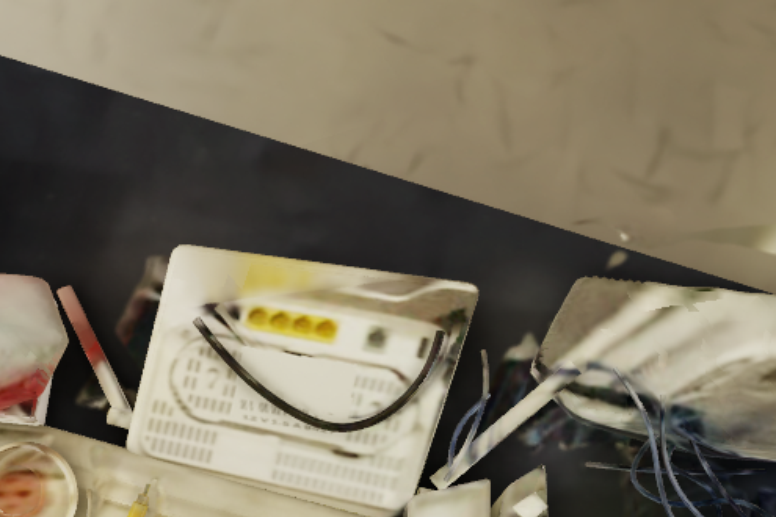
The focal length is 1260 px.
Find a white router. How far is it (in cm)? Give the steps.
Location: (293, 331)
Endpoints: (219, 476), (277, 256)
Size in pixels = sqrt((277 - 219)^2 + (476 - 256)^2) = 228 px
Actual size ≈ 15.7 cm
Distance from the camera = focal length * actual size / size in pixels = 1260 * 15.7 / 228 = 86.8 cm
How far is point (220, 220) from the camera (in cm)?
97.0
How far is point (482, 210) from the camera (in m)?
0.972
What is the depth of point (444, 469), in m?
0.868
